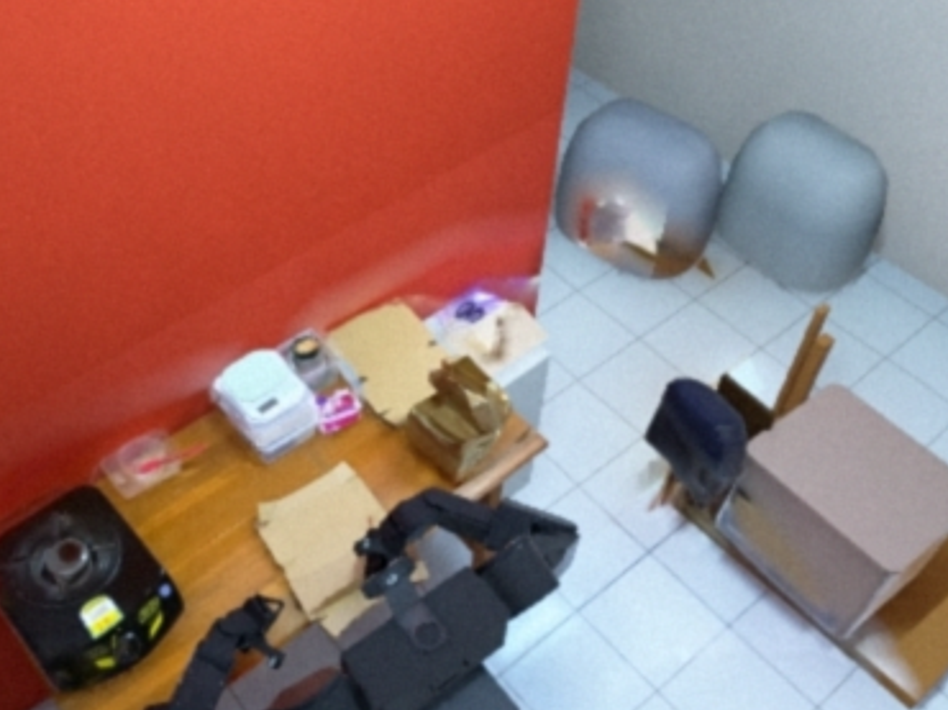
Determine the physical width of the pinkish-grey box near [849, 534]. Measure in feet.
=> 1.9 ft.
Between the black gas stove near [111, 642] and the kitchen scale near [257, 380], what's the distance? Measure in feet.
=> 2.2 ft.
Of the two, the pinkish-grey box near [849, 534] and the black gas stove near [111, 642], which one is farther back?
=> The pinkish-grey box.
